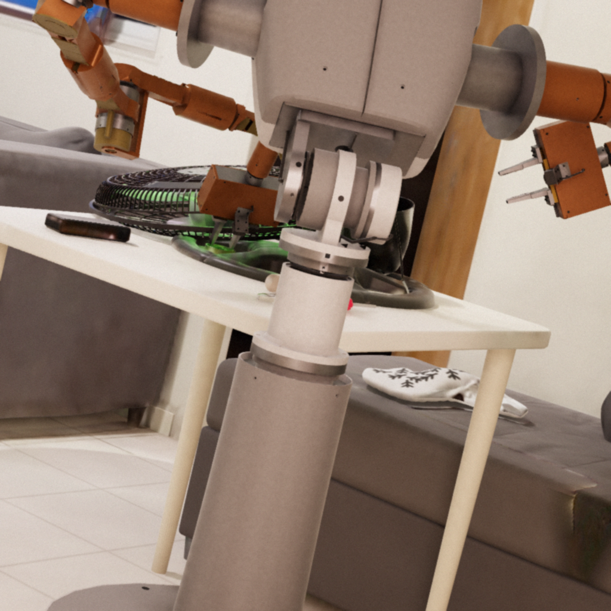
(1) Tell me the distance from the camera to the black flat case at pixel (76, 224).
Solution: 10.1ft
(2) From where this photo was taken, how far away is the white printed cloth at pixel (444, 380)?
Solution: 12.8ft
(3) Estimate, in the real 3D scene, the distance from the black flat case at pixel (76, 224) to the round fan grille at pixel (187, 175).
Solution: 1.3ft
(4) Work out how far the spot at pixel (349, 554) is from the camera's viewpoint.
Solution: 12.1ft
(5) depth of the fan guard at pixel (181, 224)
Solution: 11.5ft
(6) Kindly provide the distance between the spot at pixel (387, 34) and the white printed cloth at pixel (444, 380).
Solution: 5.3ft
